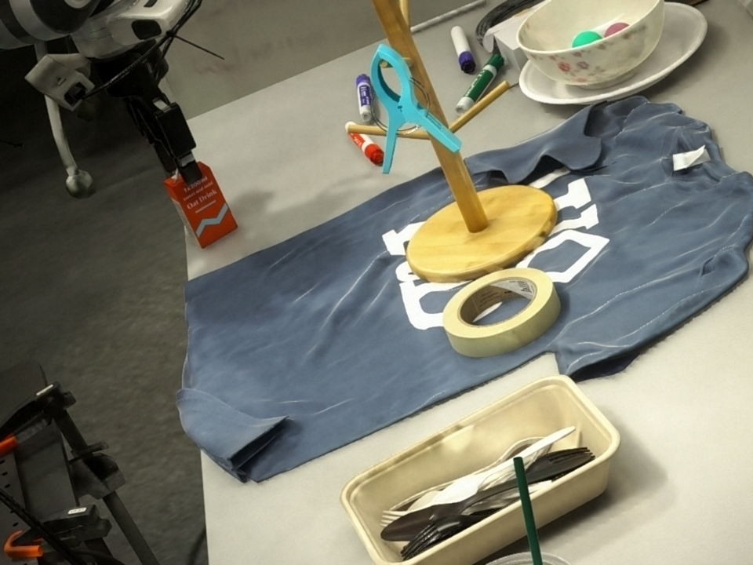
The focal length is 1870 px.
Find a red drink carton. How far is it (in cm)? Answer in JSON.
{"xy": [204, 227], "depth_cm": 216.5}
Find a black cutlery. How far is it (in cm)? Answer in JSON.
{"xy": [450, 522], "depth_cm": 150.2}
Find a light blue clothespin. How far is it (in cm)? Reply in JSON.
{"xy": [402, 106], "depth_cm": 177.0}
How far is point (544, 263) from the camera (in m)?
1.864
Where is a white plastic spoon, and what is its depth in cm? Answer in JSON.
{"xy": [475, 480], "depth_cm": 156.2}
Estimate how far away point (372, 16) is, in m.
3.093
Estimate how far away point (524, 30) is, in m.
2.194
